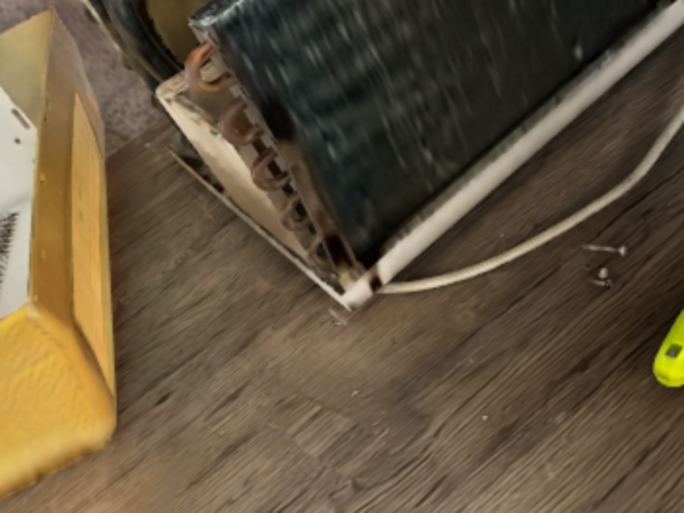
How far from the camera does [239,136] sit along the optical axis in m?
0.444

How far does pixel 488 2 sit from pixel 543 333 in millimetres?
217

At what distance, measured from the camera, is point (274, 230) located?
1.895 feet

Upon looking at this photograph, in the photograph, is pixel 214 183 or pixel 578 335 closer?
pixel 578 335

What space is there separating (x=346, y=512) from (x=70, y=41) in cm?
58.4

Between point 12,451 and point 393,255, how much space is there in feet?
0.987

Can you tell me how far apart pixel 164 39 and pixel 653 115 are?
0.396 m

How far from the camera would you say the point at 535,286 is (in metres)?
0.502

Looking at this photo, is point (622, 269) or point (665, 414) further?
point (622, 269)

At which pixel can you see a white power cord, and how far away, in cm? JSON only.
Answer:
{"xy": [523, 247], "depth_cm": 52.0}

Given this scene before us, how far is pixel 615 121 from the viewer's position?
0.572 meters

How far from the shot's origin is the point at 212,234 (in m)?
0.689

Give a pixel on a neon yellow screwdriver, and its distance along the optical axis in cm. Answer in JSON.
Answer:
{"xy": [673, 352], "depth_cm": 41.4}

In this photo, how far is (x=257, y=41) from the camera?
412 mm

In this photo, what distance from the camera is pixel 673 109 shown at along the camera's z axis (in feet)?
1.818

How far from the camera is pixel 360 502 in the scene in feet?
1.488

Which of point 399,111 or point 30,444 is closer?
point 399,111

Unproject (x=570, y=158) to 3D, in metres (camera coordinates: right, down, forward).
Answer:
(0.174, -0.075, 0.566)

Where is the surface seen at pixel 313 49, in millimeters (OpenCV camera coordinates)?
(-15, -117, 433)
